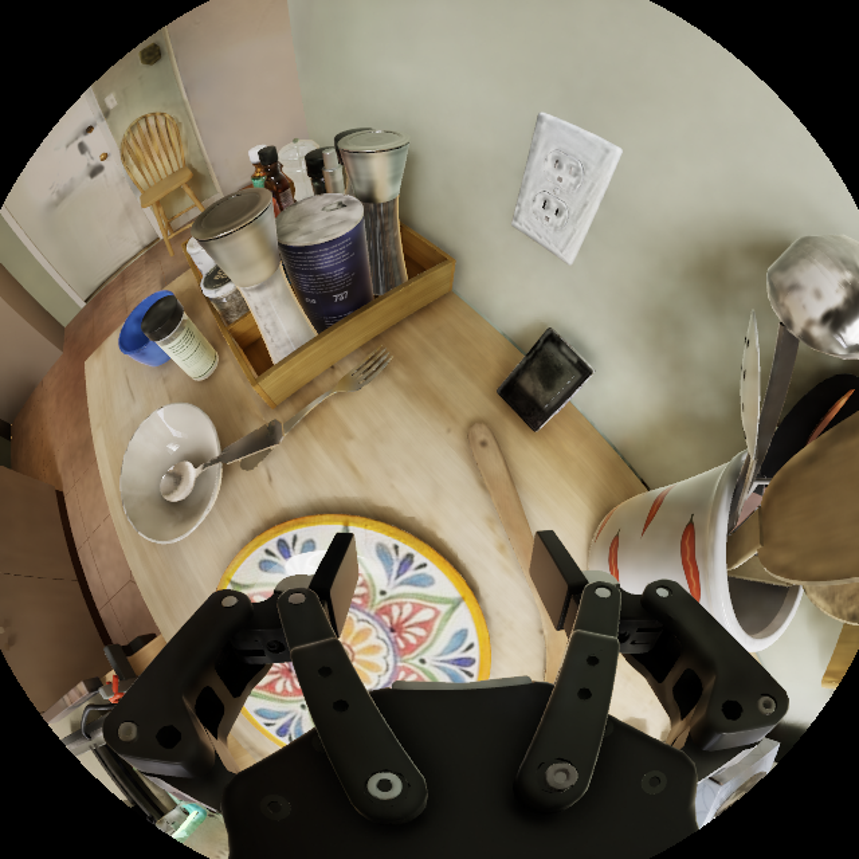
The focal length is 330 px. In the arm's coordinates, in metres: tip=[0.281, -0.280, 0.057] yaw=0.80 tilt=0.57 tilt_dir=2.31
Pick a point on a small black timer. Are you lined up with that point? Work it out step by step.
Small black timer: at (532, 401)
Spot straight below the gripper: (429, 547)
Gap right in the image ≈ 0.100 m
Gap up in the image ≈ 0.136 m
Image right, in the arm's axes = (cos(yaw), sin(yaw)) = (cos(0.80), sin(0.80)) = (0.697, 0.717)
Image up, in the arm's axes = (-sin(yaw), cos(yaw)) = (-0.717, 0.697)
Move = gap right × image right + gap up × image up = 0.100 × (0.697, 0.717) + 0.136 × (-0.717, 0.697) = (-0.028, 0.166) m
Target = tip + move = (0.281, -0.280) + (-0.028, 0.166) = (0.253, -0.114) m
Length of the move = √((-0.028)² + 0.166²) = 0.168 m
Lined up (within 0.02 m)? 0.168 ≥ 0.02, so no
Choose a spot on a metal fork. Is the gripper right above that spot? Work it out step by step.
Metal fork: at (345, 385)
Spot straight below the gripper: (429, 547)
Gap right in the image ≈ -0.089 m
Gap up in the image ≈ 0.162 m
Image right, in the arm's axes = (cos(yaw), sin(yaw)) = (cos(0.80), sin(0.80)) = (0.697, 0.717)
Image up, in the arm's axes = (-sin(yaw), cos(yaw)) = (-0.717, 0.697)
Move = gap right × image right + gap up × image up = -0.089 × (0.697, 0.717) + 0.162 × (-0.717, 0.697) = (-0.178, 0.049) m
Target = tip + move = (0.281, -0.280) + (-0.178, 0.049) = (0.103, -0.231) m
Length of the move = √((-0.178)² + 0.049²) = 0.185 m
Lined up (within 0.02 m)? 0.185 ≥ 0.02, so no
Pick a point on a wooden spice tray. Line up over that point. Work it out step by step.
Wooden spice tray: at (318, 356)
Spot straight below the gripper: (429, 547)
Gap right in the image ≈ -0.115 m
Gap up in the image ≈ 0.183 m
Image right, in the arm's axes = (cos(yaw), sin(yaw)) = (cos(0.80), sin(0.80)) = (0.697, 0.717)
Image up, in the arm's axes = (-sin(yaw), cos(yaw)) = (-0.717, 0.697)
Move = gap right × image right + gap up × image up = -0.115 × (0.697, 0.717) + 0.183 × (-0.717, 0.697) = (-0.211, 0.045) m
Target = tip + move = (0.281, -0.280) + (-0.211, 0.045) = (0.070, -0.235) m
Length of the move = √((-0.211)² + 0.045²) = 0.216 m
Lined up before moving (within 0.02 m)? 0.216 ≥ 0.02, so no
